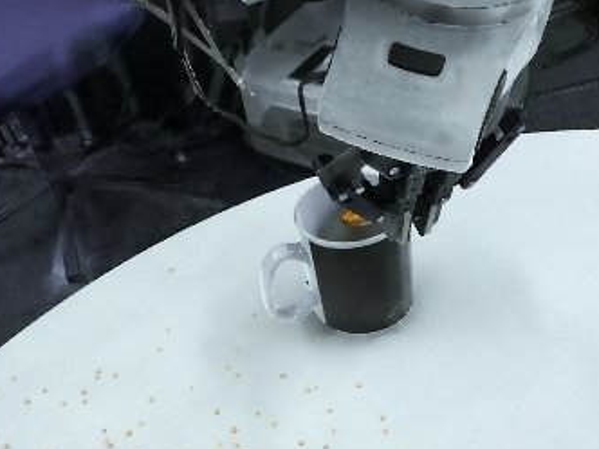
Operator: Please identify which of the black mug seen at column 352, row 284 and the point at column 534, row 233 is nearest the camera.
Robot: black mug seen at column 352, row 284
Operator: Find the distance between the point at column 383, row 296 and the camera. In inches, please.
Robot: 22.5
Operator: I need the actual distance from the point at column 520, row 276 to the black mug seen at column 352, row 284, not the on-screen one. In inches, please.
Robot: 6.3
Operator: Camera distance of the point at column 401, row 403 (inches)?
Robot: 21.4
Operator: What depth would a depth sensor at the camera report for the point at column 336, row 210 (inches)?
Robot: 24.3
